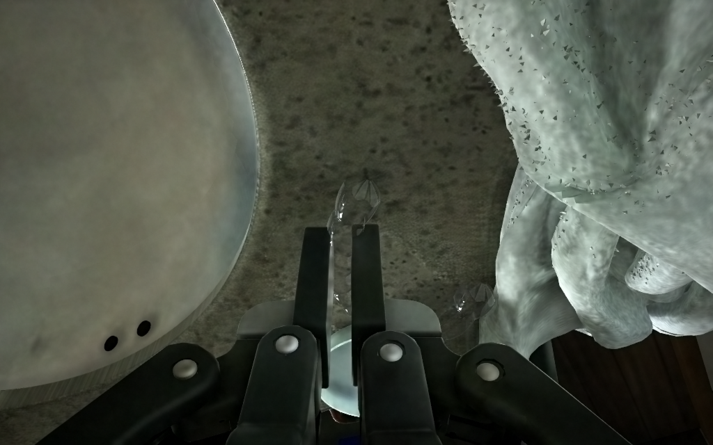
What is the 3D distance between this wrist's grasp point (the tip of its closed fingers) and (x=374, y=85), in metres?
0.113

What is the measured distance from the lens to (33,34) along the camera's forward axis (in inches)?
14.63

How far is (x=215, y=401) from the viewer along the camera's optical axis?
10.5 centimetres

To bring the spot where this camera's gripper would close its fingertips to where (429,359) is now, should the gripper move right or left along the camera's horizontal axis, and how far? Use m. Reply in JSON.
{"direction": "right", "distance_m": 0.018}

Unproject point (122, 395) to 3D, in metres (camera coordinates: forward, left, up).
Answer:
(0.099, 0.042, -0.031)

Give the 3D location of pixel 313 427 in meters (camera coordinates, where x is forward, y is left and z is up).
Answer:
(0.106, 0.008, -0.039)

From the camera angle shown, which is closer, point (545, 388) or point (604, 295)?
point (545, 388)

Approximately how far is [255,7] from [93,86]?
217 mm

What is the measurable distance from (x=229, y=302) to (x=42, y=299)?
20.3 centimetres

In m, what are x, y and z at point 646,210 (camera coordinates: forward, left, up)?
(0.158, -0.082, 0.003)

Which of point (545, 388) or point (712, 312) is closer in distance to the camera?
point (545, 388)

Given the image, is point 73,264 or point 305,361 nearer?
point 305,361

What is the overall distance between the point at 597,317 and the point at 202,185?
0.257 metres

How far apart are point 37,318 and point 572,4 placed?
16.70 inches

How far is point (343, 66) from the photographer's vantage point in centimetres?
23.7

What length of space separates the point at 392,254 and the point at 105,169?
0.241 meters

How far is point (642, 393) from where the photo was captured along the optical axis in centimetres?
182.1

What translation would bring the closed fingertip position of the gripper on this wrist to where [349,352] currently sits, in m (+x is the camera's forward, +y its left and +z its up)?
(0.190, 0.001, -0.071)

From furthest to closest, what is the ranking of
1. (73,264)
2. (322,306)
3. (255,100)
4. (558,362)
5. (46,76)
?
1. (558,362)
2. (73,264)
3. (46,76)
4. (255,100)
5. (322,306)

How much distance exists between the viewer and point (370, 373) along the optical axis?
0.341 feet

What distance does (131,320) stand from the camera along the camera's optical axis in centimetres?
39.9

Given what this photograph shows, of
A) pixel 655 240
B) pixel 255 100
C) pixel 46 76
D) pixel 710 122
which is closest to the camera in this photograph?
pixel 710 122

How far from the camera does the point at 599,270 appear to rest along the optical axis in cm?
23.6

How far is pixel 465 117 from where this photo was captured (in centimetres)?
25.1

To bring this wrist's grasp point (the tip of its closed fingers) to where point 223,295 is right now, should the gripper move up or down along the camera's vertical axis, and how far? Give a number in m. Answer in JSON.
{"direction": "down", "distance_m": 0.033}

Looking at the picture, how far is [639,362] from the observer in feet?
5.671

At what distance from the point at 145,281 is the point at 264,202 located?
17.6 centimetres
